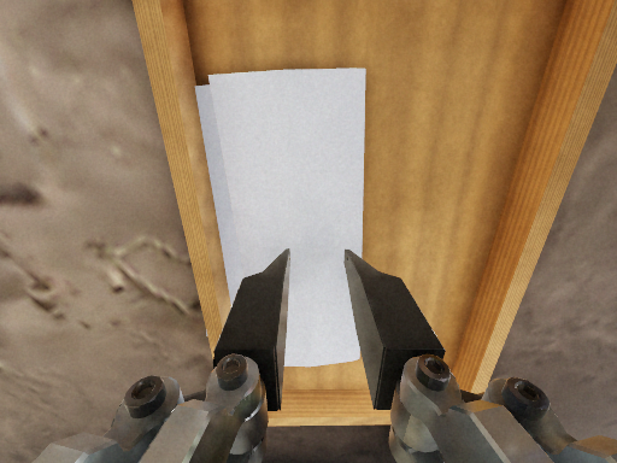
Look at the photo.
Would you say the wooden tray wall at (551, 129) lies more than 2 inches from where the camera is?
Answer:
Yep
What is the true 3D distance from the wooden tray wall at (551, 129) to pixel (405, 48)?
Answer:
Approx. 2.5 inches
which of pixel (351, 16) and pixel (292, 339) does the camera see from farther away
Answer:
Pixel (292, 339)
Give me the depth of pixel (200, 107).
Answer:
Approx. 3.8 inches
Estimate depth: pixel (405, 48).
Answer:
Approx. 3.5 inches
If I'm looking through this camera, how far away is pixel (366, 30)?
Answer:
Approx. 3.4 inches
